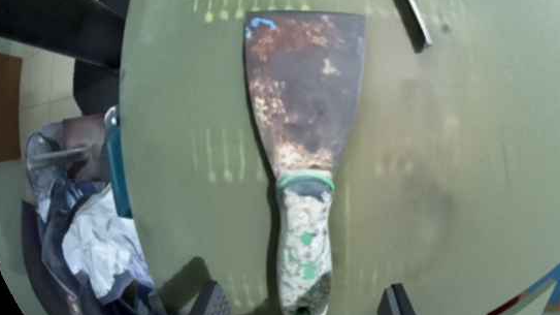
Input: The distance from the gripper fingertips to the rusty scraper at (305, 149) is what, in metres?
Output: roughly 0.070 metres
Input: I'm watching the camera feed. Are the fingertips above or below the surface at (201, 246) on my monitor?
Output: The fingertips appear below the surface at (201, 246) in the shot.
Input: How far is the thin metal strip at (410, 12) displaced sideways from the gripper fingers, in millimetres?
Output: My estimate is 65 millimetres right.
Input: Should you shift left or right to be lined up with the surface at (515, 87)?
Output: Right, that's it.
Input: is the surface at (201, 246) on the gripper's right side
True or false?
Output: false
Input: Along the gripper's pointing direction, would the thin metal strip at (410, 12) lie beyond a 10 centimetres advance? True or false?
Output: false
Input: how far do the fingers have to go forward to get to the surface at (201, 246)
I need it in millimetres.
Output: 38 millimetres along the approach axis.
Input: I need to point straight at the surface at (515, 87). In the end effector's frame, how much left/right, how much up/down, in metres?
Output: The gripper should go 0.172 metres right and 0.084 metres up.
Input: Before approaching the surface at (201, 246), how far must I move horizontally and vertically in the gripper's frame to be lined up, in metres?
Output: Aligning the claw with the surface at (201, 246) in the end effector's frame takes 0.068 metres left and 0.016 metres down.
